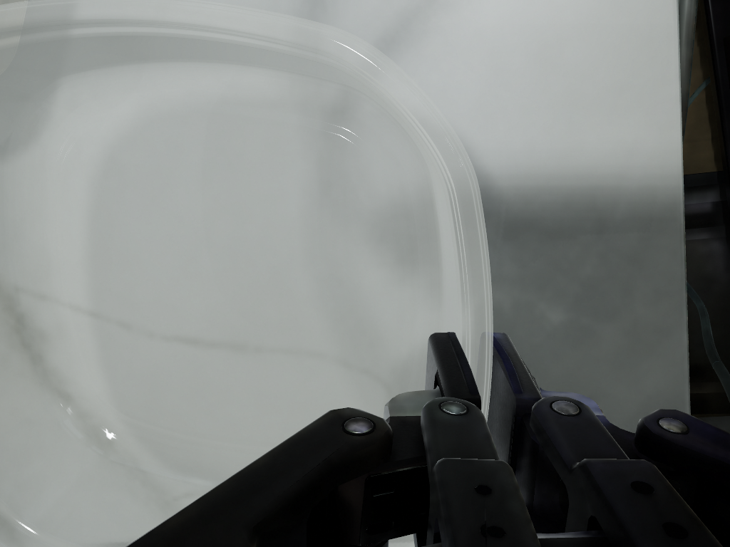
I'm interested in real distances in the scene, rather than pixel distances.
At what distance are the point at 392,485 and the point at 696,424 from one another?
0.06 meters

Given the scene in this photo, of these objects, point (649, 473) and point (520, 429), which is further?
point (520, 429)

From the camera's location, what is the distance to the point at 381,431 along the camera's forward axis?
0.385 ft

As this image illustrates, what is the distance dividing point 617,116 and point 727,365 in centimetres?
107.4

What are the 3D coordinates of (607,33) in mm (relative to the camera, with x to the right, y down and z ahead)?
(79, -78, 220)

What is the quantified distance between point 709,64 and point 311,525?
3.291 feet

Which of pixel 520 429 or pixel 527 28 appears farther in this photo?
pixel 527 28

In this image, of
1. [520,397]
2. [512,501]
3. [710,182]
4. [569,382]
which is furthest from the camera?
[710,182]

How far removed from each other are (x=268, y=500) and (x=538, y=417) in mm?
52

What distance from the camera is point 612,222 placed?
0.779 ft

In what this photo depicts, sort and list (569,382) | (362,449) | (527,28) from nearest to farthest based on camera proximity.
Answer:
(362,449) < (527,28) < (569,382)

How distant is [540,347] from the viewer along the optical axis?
0.26 meters

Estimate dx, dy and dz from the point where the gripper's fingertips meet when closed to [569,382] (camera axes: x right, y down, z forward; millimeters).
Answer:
(54, 19, 88)

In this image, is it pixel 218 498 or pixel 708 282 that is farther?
pixel 708 282

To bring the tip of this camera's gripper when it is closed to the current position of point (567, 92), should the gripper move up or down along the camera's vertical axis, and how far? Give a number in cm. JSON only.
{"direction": "up", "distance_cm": 8.4}

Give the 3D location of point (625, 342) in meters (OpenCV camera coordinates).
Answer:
(0.096, 0.025, 0.249)

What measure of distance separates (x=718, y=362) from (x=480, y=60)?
351mm

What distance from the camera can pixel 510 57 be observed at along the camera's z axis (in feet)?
0.75

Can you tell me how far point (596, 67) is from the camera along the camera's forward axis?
224 millimetres

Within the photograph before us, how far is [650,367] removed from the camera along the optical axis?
249 millimetres

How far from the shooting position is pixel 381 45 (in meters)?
0.24

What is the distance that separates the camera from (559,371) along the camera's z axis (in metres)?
0.26

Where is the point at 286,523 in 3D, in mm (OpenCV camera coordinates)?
(-12, 37, 99)

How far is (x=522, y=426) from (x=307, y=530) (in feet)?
0.15

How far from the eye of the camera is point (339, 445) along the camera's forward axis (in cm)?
11.3

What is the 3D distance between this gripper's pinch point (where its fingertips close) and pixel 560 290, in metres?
0.09

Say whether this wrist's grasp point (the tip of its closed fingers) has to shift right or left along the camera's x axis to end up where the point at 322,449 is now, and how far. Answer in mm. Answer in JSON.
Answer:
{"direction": "left", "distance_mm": 31}
